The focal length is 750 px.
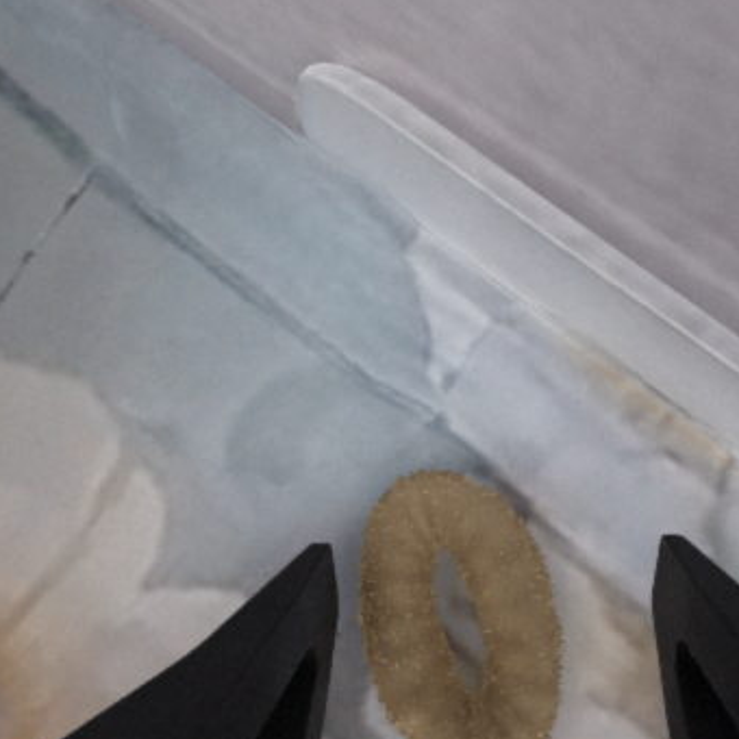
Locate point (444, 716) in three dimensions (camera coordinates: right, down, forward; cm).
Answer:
(1.2, 5.3, 10.7)

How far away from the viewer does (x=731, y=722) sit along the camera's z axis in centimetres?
8.8

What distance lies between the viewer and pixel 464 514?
0.365 feet

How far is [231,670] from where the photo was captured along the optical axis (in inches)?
3.05

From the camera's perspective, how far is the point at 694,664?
0.093m

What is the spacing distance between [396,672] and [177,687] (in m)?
0.043

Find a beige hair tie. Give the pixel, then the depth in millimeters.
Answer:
(398, 640), 110 millimeters

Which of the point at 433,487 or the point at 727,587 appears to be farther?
the point at 433,487

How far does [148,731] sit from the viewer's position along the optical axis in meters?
0.068

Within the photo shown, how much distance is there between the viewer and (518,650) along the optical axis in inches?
4.18

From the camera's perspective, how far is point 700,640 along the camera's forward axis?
83mm

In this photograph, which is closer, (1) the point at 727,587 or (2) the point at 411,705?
(1) the point at 727,587

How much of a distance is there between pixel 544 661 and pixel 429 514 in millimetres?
28

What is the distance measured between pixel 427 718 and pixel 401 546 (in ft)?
0.082

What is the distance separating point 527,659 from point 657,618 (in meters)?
0.020

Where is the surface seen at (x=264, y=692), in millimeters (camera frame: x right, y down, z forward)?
(-11, 37, 83)

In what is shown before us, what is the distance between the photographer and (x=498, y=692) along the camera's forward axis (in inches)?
4.23
